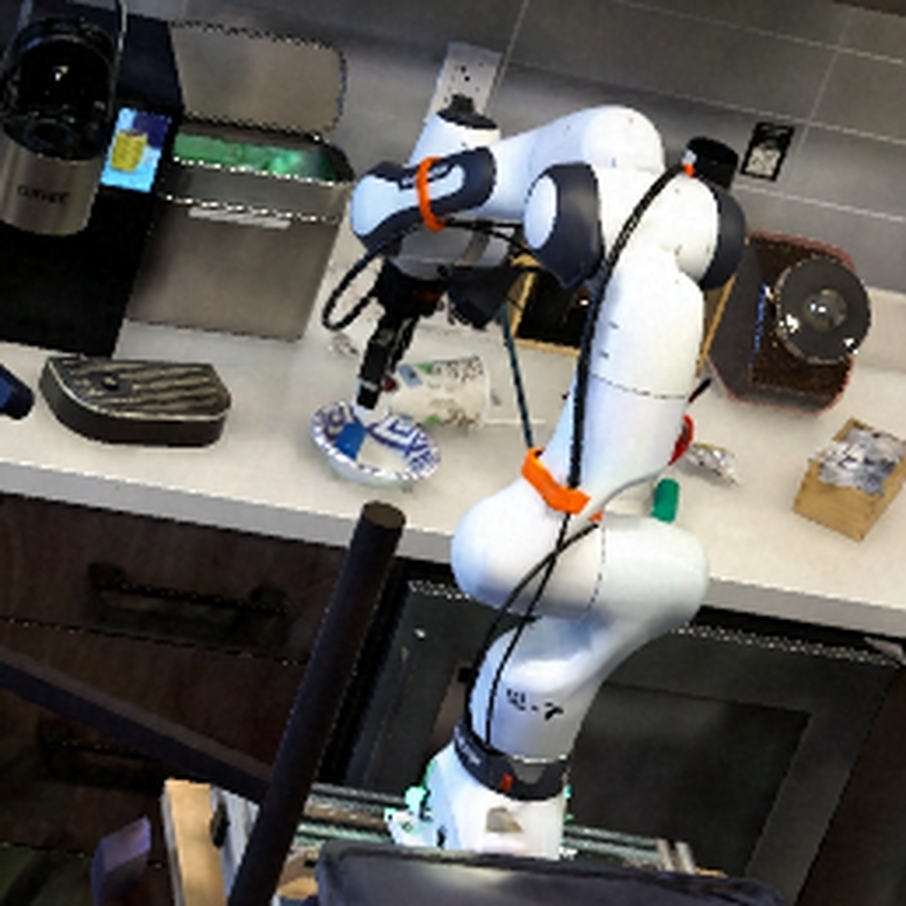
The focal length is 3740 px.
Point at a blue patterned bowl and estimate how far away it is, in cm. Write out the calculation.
Pixel: (400, 439)
Opposite edges: (311, 428), (436, 469)
Span in the image = √((436 − 311)² + (469 − 428)²) = 132 px
Physical span ≈ 14.7 cm
Distance = focal length × physical span / span in the image = 3740 × 14.7 / 132 = 416.5 cm
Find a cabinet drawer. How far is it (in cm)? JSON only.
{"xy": [225, 585], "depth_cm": 411.5}
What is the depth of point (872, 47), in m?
4.566
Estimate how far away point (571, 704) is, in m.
3.608
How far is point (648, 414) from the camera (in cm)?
348.4
